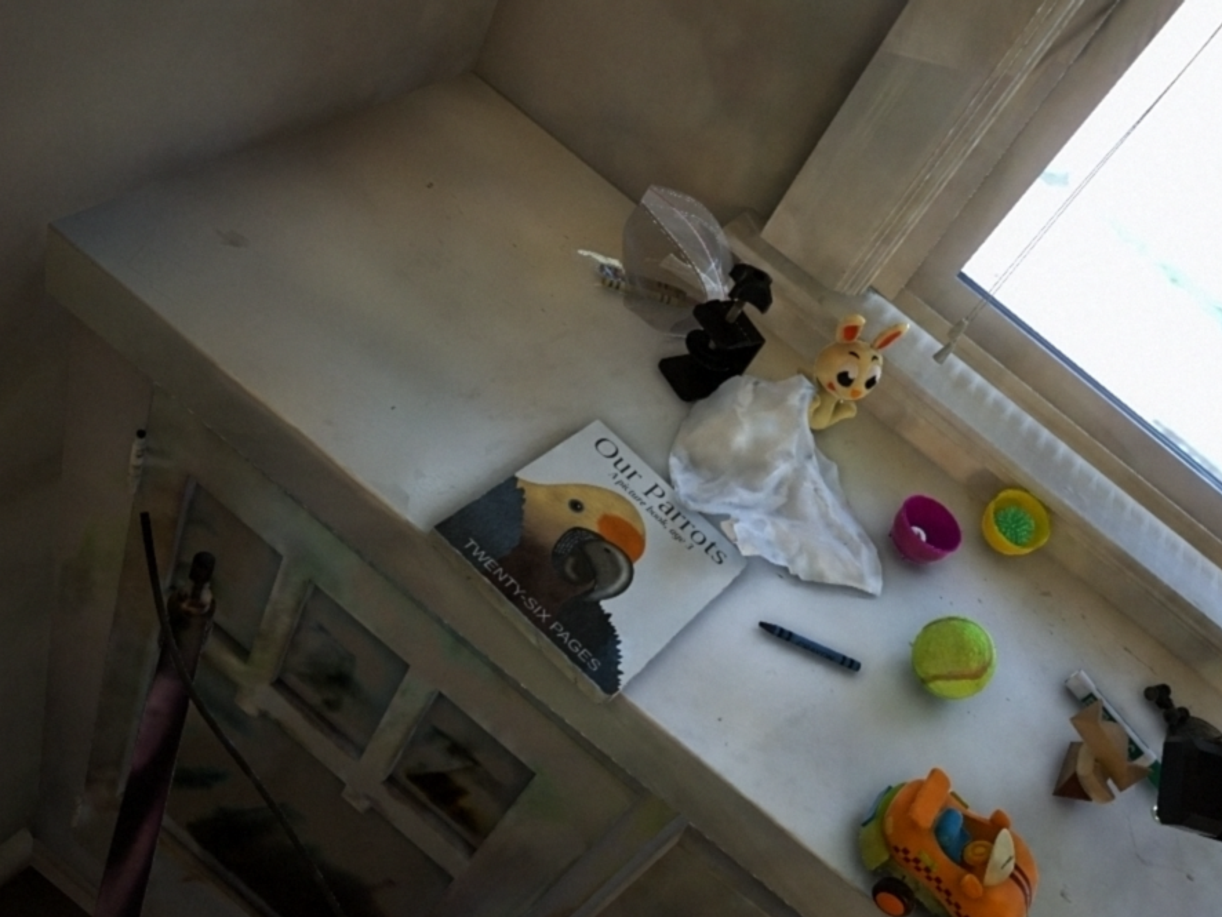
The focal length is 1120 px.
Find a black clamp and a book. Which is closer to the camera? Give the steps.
Black clamp: at (712, 363), depth ≈ 92.0 cm
Book: at (552, 564), depth ≈ 74.6 cm
Depths: 74.6 < 92.0
Closer: book
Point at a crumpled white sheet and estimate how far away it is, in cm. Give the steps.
Pixel: (768, 501)
Endpoints: (723, 382), (795, 574)
Span in the image = sqrt((795 - 723)^2 + (574 - 382)^2) = 205 px
Real span ≈ 17.2 cm
Depth = focal length * real span / span in the image = 1120 * 17.2 / 205 = 94.0 cm
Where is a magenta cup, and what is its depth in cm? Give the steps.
Pixel: (941, 537)
Endpoints: (905, 500), (941, 559)
Span in the image = sqrt((941 - 905)^2 + (559 - 500)^2) = 69 px
Real span ≈ 5.7 cm
Depth = focal length * real span / span in the image = 1120 * 5.7 / 69 = 92.5 cm
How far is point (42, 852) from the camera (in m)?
1.45
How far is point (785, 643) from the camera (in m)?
0.82
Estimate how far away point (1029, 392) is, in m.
1.03
